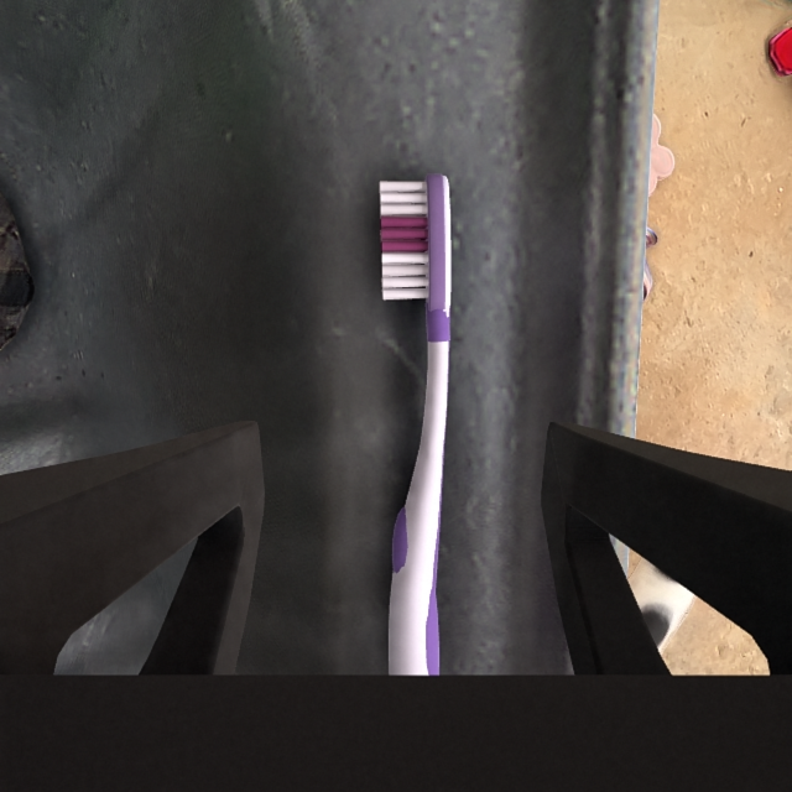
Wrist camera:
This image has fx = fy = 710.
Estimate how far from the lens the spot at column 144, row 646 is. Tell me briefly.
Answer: Estimated at 10.3 inches.
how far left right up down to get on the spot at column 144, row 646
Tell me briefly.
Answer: Move 3.7 inches to the left and 5.5 inches down.
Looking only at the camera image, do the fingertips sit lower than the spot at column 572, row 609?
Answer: No.
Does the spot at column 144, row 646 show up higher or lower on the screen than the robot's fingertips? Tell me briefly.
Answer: The spot at column 144, row 646 is lower in the picture.
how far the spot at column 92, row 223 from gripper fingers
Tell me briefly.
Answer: Around 8.7 inches to the spot at column 92, row 223.
